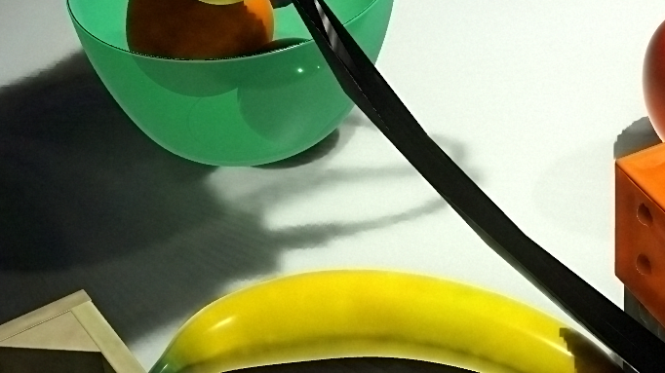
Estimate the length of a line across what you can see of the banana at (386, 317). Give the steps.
Real size ≈ 3.3 cm
Opposite edges: (386, 270), (386, 357)
Apparent size = 357 - 270 = 87 px
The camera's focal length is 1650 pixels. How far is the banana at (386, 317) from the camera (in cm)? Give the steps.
Distance = focal length * real size / apparent size = 1650 * 3.3 / 87 = 62.6 cm
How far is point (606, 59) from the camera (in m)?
0.826
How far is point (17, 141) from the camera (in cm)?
80.4
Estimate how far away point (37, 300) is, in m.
0.703
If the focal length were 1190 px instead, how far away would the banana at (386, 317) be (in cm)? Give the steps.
Distance = focal length * real size / apparent size = 1190 * 3.3 / 87 = 45.1 cm
